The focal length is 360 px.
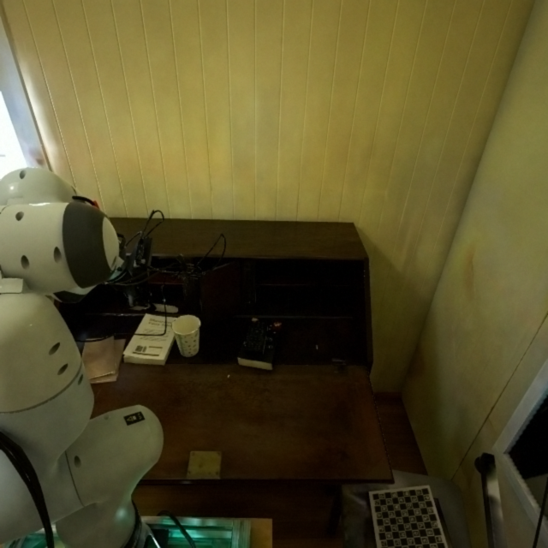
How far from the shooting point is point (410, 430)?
73.32 inches

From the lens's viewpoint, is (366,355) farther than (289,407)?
Yes

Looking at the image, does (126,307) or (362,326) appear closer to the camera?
(362,326)

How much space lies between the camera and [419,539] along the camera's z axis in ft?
3.273

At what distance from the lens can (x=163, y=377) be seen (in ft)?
3.558

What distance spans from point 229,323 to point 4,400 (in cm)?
91.8

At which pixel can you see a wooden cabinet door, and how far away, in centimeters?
(224, 282), 120.8 centimeters

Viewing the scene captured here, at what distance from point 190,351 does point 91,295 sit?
0.496 metres

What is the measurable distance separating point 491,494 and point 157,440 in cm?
57.3

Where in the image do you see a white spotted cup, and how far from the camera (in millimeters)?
[188,344], 1109 millimeters

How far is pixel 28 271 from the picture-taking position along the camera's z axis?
15.63 inches

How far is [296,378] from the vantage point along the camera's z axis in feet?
3.601

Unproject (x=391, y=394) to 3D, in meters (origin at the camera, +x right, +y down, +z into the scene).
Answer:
(0.659, 0.673, 2.021)

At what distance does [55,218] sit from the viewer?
1.338 feet

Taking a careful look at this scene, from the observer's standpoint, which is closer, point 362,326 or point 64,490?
point 64,490

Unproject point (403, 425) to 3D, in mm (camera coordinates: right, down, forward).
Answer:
(678, 789, 1886)

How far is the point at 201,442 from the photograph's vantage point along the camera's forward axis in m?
0.945

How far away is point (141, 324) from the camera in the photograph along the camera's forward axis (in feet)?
4.005

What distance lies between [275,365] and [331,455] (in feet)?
1.002
